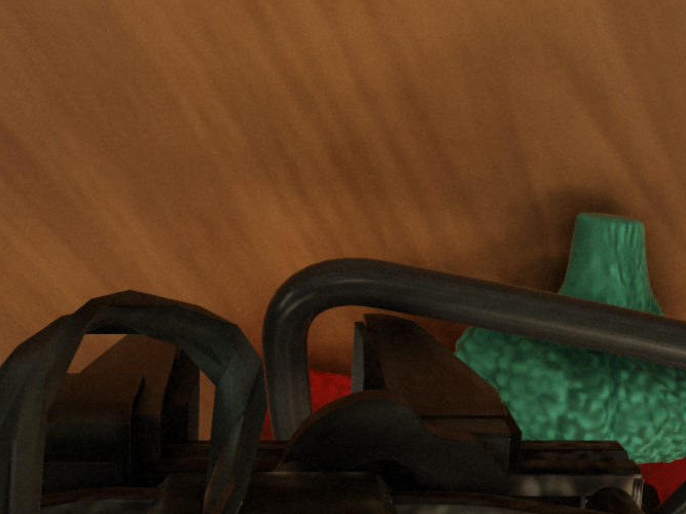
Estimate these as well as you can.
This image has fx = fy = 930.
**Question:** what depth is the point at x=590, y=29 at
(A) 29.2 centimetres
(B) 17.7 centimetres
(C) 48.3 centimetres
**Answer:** (B) 17.7 centimetres

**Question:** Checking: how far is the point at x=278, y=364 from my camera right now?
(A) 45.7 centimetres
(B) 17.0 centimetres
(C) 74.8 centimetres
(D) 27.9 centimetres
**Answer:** (B) 17.0 centimetres

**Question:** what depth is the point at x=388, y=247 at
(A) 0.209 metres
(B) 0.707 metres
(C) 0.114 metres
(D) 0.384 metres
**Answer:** (A) 0.209 metres

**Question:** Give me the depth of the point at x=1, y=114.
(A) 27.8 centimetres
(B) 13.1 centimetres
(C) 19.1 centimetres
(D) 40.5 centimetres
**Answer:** (C) 19.1 centimetres

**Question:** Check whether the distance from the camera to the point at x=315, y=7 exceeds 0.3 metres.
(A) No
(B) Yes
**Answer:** (A) No

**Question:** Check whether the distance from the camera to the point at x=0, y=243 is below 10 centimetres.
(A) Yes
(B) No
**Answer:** (B) No

